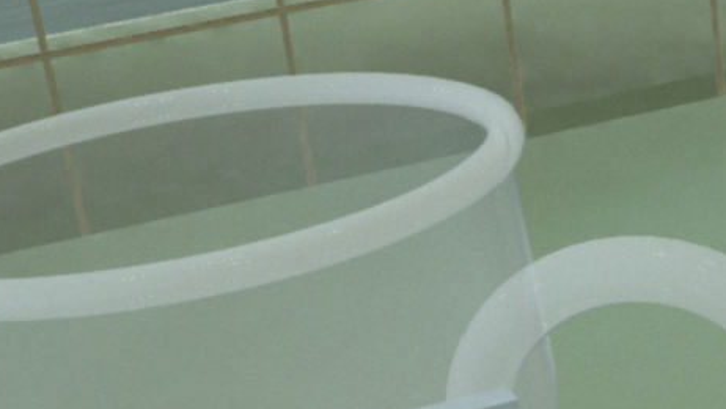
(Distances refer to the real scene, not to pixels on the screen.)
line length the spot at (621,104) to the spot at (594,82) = 1.9 centimeters
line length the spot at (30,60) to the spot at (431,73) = 16.9 centimeters
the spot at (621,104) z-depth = 51.2 centimeters
